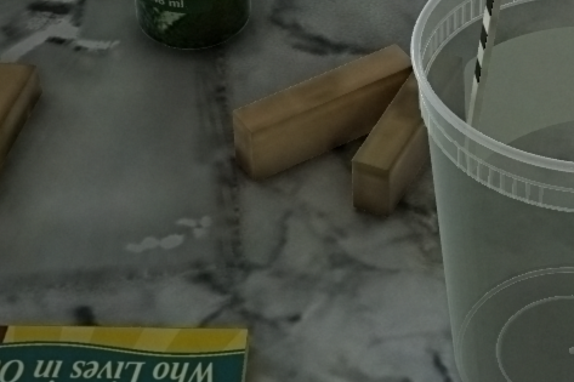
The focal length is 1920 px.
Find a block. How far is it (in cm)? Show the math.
Position in the image: (262, 134)
Edges: (310, 78), (338, 145)
Apparent size = √((338 - 310)² + (145 - 78)²) = 73 px
Actual size ≈ 2.9 cm
Distance from the camera = focal length × actual size / apparent size = 1920 × 2.9 / 73 = 76.3 cm
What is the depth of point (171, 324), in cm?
67.8
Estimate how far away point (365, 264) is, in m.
0.706
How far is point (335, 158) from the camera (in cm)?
75.2
